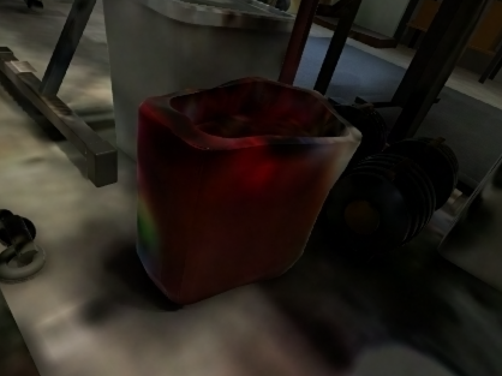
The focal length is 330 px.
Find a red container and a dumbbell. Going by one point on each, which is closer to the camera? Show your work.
Red container: pixel (256, 186), depth ≈ 40.7 cm
Dumbbell: pixel (398, 180), depth ≈ 62.4 cm
Compare the depths: 40.7 < 62.4
Closer to the camera: red container
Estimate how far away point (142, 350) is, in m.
0.46
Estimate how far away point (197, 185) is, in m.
0.37
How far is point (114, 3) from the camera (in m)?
0.61
